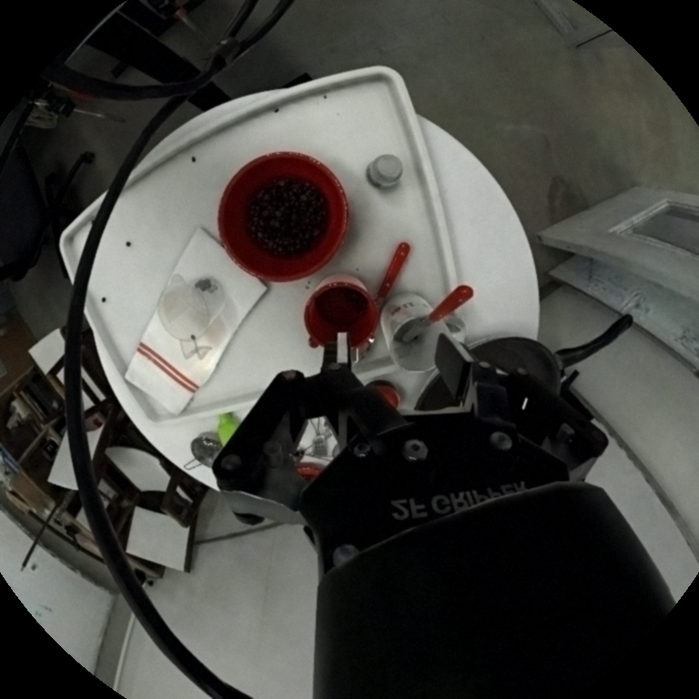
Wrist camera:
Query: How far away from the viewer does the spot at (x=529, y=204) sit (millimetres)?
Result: 967
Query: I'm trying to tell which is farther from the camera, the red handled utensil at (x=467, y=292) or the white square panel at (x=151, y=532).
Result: white square panel
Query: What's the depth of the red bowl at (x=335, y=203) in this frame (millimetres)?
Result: 324
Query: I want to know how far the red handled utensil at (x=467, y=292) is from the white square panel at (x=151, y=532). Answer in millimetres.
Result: 1843
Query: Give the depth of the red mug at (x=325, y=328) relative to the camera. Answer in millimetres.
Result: 401
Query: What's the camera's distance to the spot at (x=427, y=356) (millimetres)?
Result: 387
